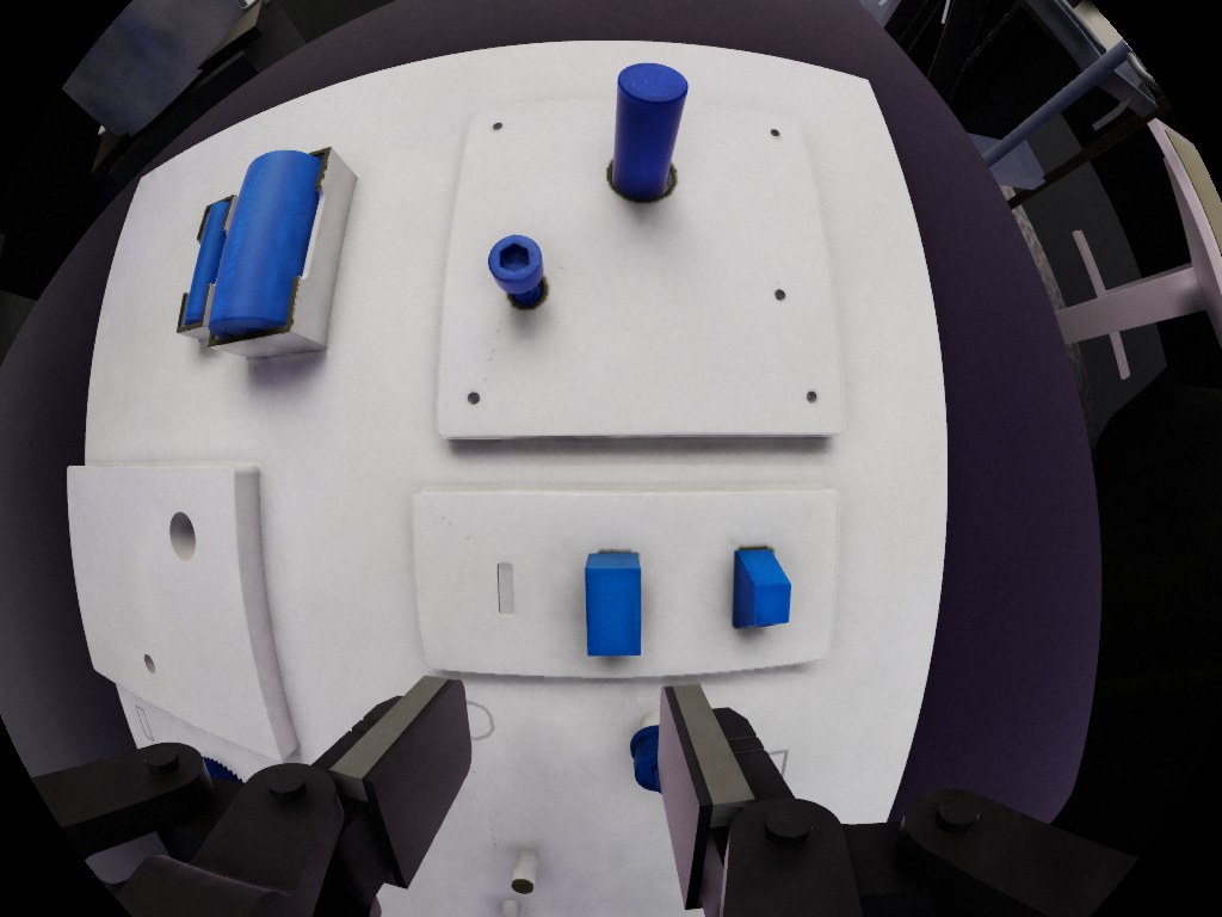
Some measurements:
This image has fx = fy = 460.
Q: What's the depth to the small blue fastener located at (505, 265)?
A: 100 millimeters.
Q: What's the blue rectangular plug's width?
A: 12 millimeters.
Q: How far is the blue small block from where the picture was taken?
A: 98 millimeters.
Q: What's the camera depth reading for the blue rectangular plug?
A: 97 millimeters.
